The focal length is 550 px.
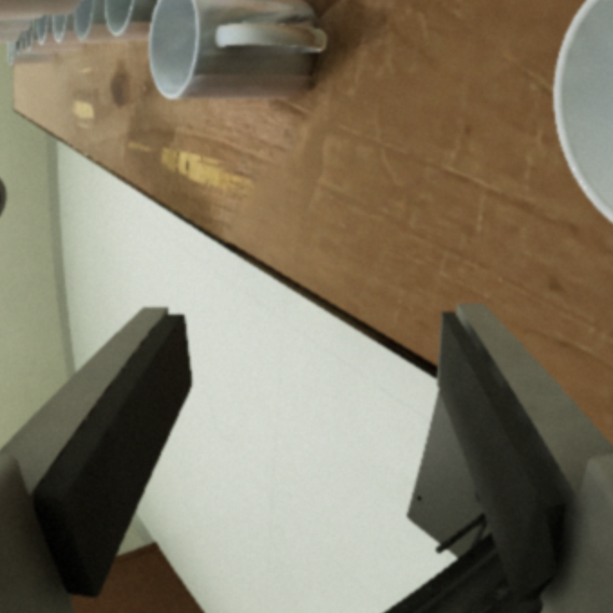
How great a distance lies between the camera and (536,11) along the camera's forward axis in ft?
0.756

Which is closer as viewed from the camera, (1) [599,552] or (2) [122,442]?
(1) [599,552]

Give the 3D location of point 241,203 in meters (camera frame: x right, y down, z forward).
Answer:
(-0.058, -0.092, 0.487)

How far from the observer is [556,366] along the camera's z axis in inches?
10.63

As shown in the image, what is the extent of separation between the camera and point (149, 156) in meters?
0.641

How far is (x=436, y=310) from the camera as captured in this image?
331 mm

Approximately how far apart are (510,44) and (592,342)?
0.515ft

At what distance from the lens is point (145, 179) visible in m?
0.663

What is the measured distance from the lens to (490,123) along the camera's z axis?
270mm

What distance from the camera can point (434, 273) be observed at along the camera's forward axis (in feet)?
1.069

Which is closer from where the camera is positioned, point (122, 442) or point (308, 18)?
point (122, 442)

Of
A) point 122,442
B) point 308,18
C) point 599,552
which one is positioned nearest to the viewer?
point 599,552

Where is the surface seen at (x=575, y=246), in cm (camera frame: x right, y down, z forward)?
(13.2, -2.8, 24.7)

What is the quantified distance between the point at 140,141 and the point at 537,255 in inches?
21.41

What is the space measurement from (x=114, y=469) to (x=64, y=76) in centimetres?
109.1

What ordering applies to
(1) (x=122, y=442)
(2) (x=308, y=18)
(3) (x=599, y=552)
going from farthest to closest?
(2) (x=308, y=18), (1) (x=122, y=442), (3) (x=599, y=552)

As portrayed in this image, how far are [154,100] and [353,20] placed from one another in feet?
1.140

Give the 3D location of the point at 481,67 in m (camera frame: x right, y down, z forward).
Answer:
(0.093, -0.126, 0.265)

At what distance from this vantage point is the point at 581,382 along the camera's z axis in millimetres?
259

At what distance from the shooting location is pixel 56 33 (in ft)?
1.962

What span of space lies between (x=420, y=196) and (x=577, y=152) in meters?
0.176

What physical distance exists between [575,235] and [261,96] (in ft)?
0.786
